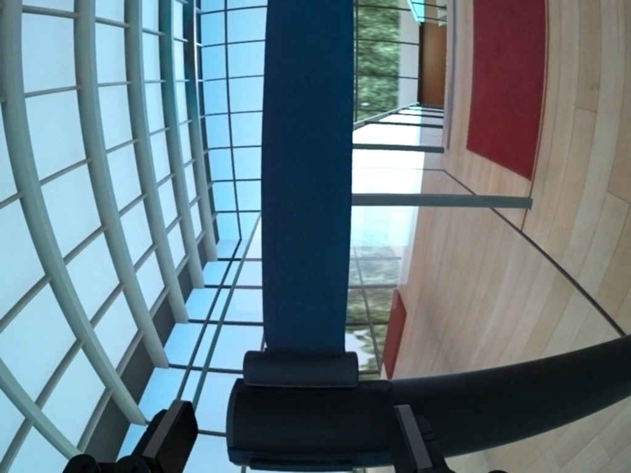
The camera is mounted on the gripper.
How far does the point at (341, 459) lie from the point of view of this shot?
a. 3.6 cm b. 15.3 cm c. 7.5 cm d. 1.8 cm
b
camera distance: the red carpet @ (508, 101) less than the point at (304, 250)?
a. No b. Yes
a
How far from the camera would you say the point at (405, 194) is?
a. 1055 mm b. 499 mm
a
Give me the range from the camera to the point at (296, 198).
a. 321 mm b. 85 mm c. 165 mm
c
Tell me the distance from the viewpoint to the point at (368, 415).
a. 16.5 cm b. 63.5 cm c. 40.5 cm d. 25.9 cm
a
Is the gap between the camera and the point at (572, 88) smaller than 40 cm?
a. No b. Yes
a
